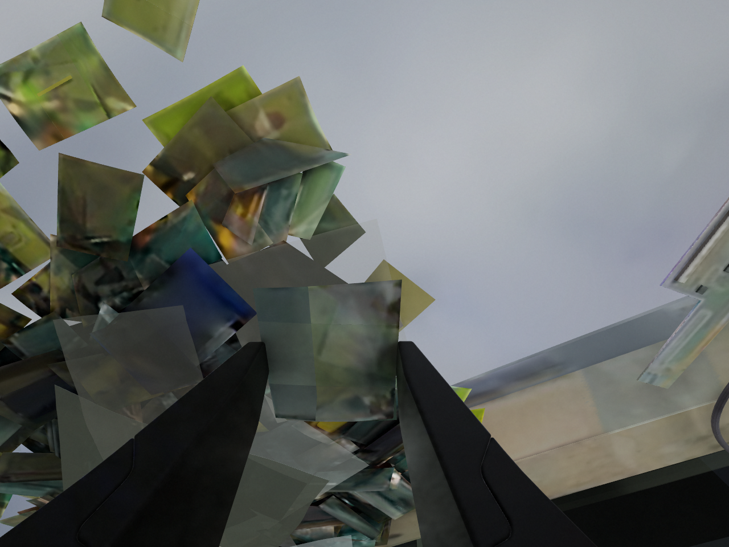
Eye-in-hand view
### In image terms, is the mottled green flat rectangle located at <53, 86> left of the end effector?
Yes.

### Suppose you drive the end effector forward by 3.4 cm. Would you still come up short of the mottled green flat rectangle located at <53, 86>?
Yes.

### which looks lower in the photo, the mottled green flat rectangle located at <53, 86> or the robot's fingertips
The robot's fingertips.

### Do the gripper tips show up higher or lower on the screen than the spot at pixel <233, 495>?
Higher.

